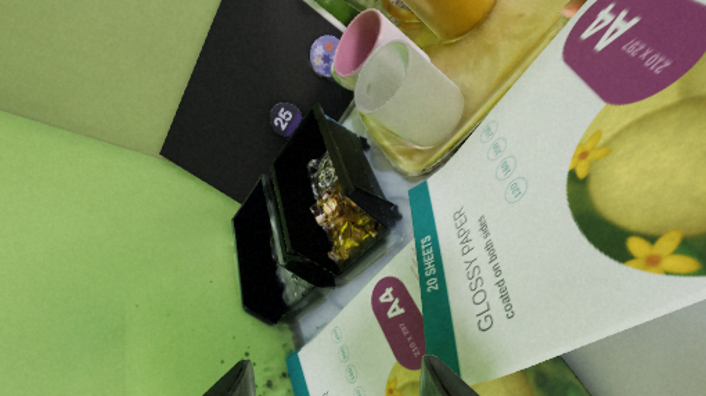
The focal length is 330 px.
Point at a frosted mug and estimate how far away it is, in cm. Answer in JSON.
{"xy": [418, 103], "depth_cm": 34.0}
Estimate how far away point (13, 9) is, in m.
0.432
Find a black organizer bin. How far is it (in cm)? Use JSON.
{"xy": [309, 137], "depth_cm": 50.2}
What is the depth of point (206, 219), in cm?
60.2
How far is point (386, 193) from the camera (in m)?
0.450
